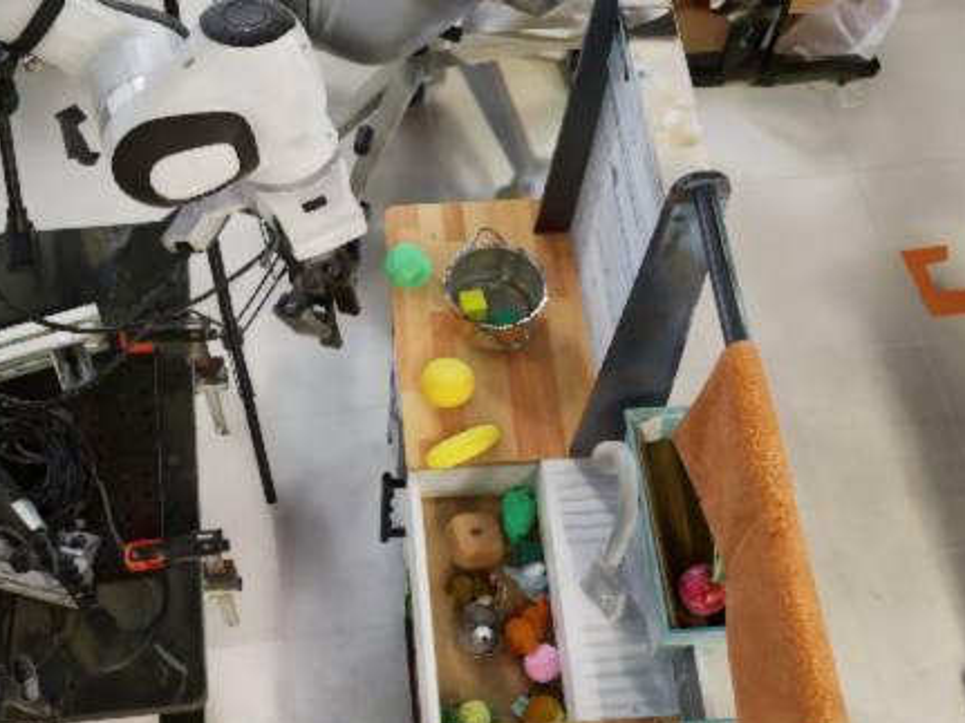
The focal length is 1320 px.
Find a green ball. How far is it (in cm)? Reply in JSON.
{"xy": [413, 267], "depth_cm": 167.5}
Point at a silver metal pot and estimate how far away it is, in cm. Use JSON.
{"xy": [502, 274], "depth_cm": 173.2}
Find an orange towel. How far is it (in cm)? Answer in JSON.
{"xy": [771, 596], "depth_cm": 100.4}
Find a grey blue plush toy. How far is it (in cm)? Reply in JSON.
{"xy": [533, 580], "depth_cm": 160.4}
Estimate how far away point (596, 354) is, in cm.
165.9
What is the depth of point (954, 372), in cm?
236.9
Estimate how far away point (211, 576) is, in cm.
143.6
